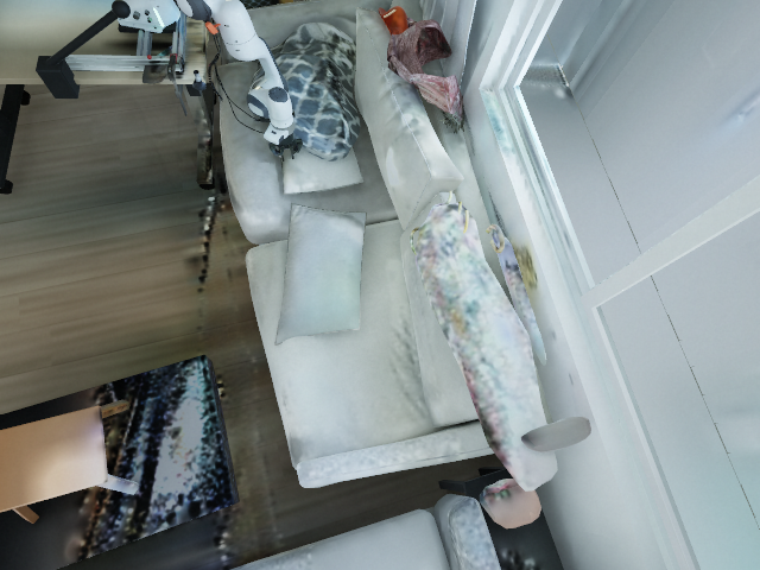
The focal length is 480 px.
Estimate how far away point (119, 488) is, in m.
1.51
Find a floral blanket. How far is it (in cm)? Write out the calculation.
Pixel: (469, 290)
Edge pixels: (446, 201), (540, 485)
Span in the image = √((540 - 446)² + (485 - 201)²) = 299 px
Physical span ≈ 94.5 cm
Distance = focal length · physical span / span in the image = 480 · 94.5 / 299 = 151.7 cm
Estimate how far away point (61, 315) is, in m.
2.18
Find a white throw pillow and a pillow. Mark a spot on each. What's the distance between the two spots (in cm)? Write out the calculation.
White throw pillow: at (329, 267), depth ≈ 188.4 cm
Pillow: at (304, 163), depth ≈ 205.2 cm
Gap in the image plane ≈ 46.9 cm
Depth gap = 205.2 - 188.4 = 16.8 cm
Straight-line distance = √(gap in the image plane² + depth gap²) = √(46.9² + 16.8²) = 49.8 cm
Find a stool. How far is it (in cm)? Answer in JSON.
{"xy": [50, 443], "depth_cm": 142.7}
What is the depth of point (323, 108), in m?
2.04
